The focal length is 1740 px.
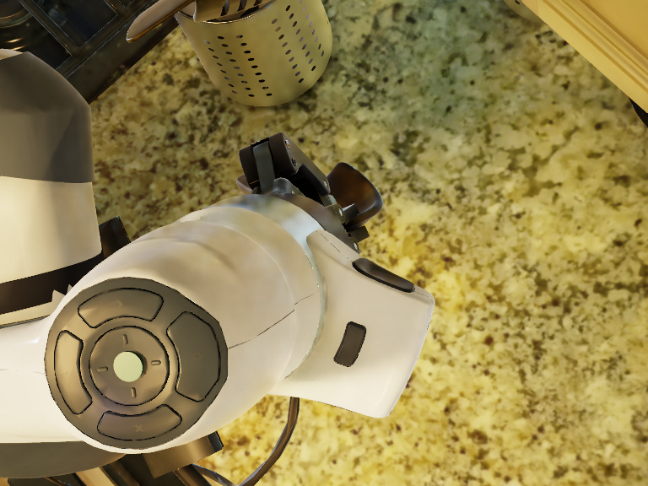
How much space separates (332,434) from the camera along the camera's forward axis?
1.435 metres

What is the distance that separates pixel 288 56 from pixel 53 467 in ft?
2.483

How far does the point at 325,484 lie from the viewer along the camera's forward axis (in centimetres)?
142.3

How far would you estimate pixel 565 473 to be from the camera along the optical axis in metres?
1.393

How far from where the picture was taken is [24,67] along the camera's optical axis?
0.741 m

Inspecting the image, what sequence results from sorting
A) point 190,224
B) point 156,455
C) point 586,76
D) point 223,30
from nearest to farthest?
point 190,224, point 156,455, point 223,30, point 586,76

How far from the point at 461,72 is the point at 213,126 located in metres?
0.224

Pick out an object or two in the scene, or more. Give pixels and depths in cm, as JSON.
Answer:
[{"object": "stove grate", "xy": [94, 43], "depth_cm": 157.4}, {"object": "silver utensil holder", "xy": [314, 42], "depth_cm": 148.1}]

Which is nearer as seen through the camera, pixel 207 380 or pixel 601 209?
pixel 207 380

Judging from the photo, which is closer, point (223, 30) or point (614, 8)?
point (614, 8)

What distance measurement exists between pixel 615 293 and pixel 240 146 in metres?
0.351

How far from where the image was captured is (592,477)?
1.388m

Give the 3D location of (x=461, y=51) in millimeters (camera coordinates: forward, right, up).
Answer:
(1522, 120, 167)

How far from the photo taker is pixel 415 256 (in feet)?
4.824

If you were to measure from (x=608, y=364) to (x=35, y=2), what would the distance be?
628 millimetres

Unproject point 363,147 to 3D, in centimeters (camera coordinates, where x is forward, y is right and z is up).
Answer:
(150.9, 3.4, 8.3)

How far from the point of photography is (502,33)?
4.989ft

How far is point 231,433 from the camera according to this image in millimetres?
1449
